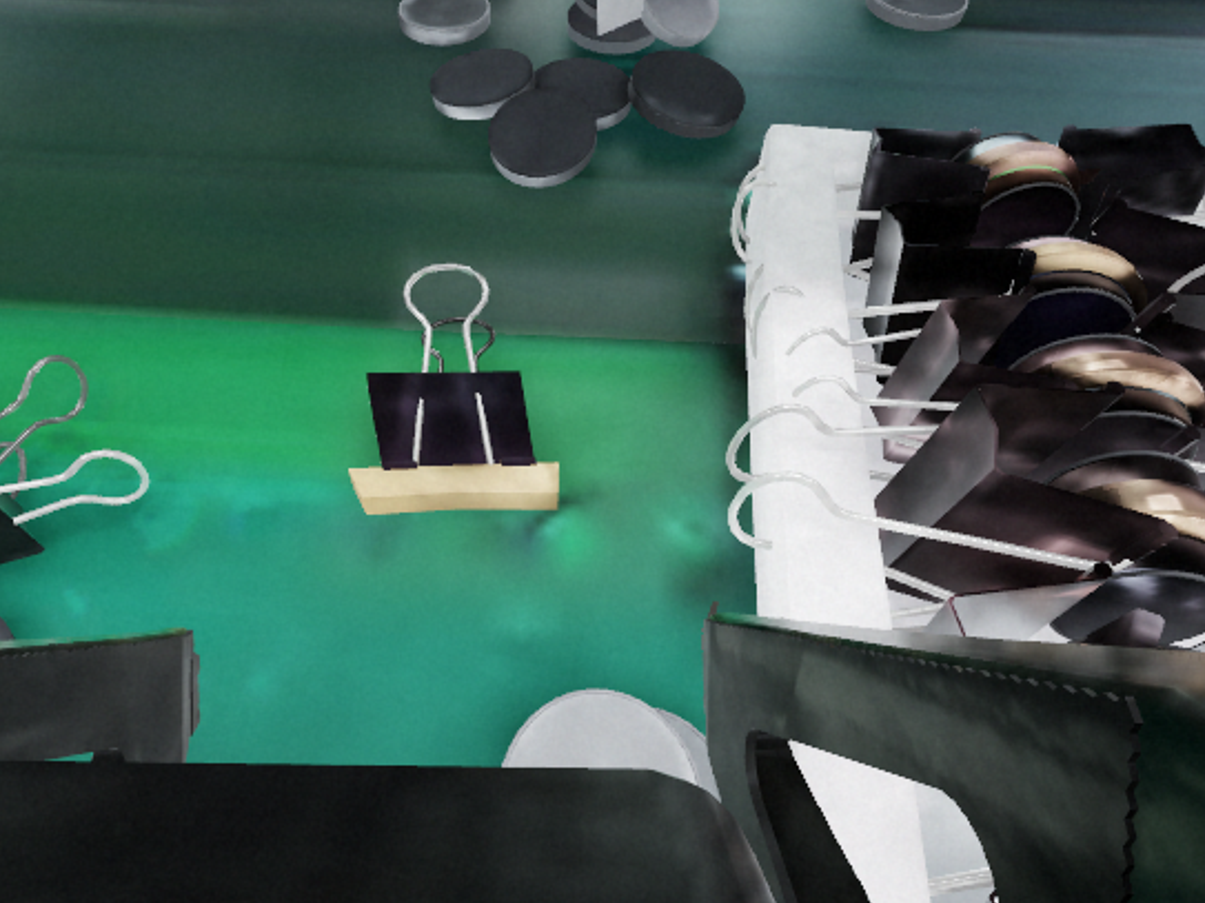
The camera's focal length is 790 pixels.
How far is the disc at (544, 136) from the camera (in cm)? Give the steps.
Physical size ≈ 3.9 cm
Endpoints: (488, 136), (596, 136)
Size in the image = 596 − 488 = 108 px
Distance from the camera = focal length × physical size ÷ size in the image = 790 × 3.9 ÷ 108 = 28.5 cm
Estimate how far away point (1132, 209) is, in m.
0.187
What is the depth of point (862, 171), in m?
0.233
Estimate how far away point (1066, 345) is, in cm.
17.1
